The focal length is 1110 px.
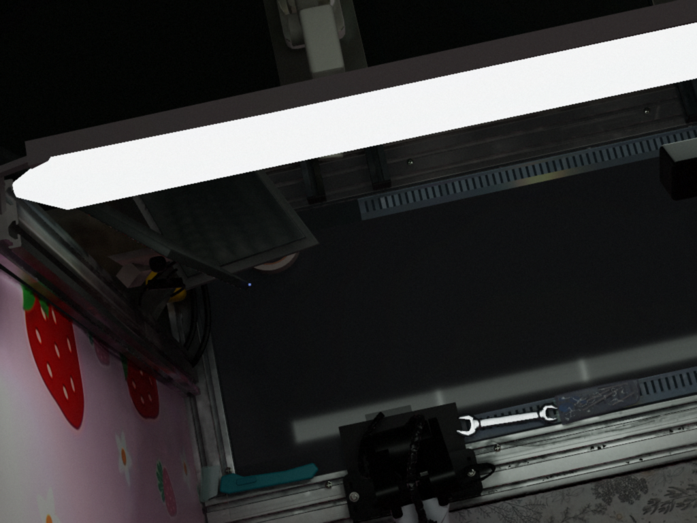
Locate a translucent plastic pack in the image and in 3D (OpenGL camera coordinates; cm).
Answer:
(615,396), at (40.0, -20.2, -165.8)

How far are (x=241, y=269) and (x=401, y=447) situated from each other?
0.973 feet

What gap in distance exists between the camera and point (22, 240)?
915 millimetres

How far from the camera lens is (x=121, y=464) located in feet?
4.08

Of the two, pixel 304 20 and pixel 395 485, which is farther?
pixel 304 20

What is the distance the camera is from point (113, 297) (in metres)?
1.22

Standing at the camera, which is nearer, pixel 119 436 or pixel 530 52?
pixel 530 52

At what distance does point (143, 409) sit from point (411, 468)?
393mm

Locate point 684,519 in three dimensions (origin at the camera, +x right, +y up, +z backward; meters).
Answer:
(0.493, -0.379, -1.624)

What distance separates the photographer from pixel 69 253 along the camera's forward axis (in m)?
1.06

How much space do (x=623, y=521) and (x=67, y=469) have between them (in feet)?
2.99

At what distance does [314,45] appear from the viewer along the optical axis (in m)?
1.56

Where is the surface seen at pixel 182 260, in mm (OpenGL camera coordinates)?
(-160, 1, -1068)

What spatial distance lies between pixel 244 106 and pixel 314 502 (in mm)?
943

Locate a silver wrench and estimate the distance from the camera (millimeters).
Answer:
(476,421), 1662 millimeters

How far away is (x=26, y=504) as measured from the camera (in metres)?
0.91

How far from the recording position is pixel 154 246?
103.7cm

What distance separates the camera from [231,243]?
1363mm

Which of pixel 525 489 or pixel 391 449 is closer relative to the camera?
pixel 391 449
